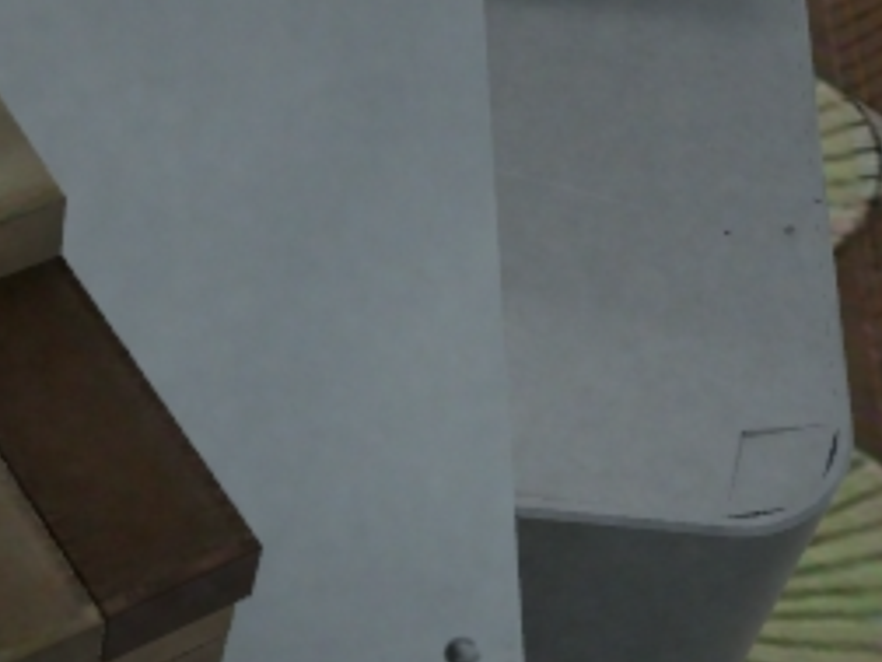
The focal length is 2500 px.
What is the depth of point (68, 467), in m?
0.321
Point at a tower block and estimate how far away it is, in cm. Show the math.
Position in the image: (183, 569)
Edges: (1, 277), (191, 622)
Apparent size = sqrt((191 - 1)^2 + (622 - 277)^2) = 394 px
Physical size: about 5.4 cm
Depth = focal length * physical size / apparent size = 2500 * 5.4 / 394 = 34.3 cm
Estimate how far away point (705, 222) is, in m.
0.936
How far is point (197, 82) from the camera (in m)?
0.552
